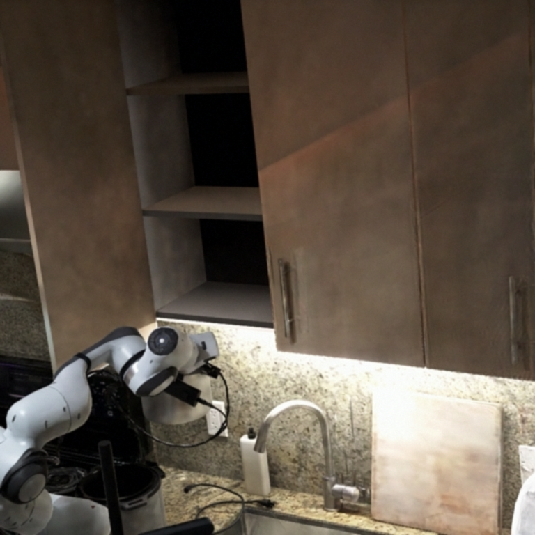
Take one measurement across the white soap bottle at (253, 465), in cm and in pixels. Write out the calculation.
Actual span ≈ 7.7 cm
Endpoints: (242, 467), (267, 464)
Span in pixels = √((267 - 242)² + (467 - 464)²) = 25 px
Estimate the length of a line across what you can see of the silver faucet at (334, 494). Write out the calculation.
Actual span ≈ 10.8 cm
Endpoints: (333, 475), (336, 511)
Span in pixels = √((336 - 333)² + (511 - 475)²) = 36 px
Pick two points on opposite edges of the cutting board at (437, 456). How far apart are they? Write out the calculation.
Actual span ≈ 38.1 cm
Endpoints: (436, 532), (438, 395)
Span in pixels = √((438 - 436)² + (532 - 395)²) = 137 px
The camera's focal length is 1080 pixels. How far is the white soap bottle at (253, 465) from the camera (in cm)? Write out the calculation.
Distance from the camera = focal length · actual span / span in pixels = 1080 · 7.7 / 25 = 332.6 cm
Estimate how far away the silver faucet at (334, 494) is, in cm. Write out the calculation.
Distance from the camera = focal length · actual span / span in pixels = 1080 · 10.8 / 36 = 324.0 cm
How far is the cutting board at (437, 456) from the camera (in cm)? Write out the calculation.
Distance from the camera = focal length · actual span / span in pixels = 1080 · 38.1 / 137 = 300.4 cm
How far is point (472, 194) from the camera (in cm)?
238.2
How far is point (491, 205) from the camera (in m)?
2.368
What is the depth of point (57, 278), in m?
2.609
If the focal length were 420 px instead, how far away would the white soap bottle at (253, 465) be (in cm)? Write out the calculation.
Distance from the camera = focal length · actual span / span in pixels = 420 · 7.7 / 25 = 129.4 cm
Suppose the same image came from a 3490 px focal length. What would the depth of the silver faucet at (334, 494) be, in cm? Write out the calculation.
Distance from the camera = focal length · actual span / span in pixels = 3490 · 10.8 / 36 = 1047.0 cm
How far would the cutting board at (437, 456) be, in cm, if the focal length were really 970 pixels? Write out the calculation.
Distance from the camera = focal length · actual span / span in pixels = 970 · 38.1 / 137 = 269.8 cm
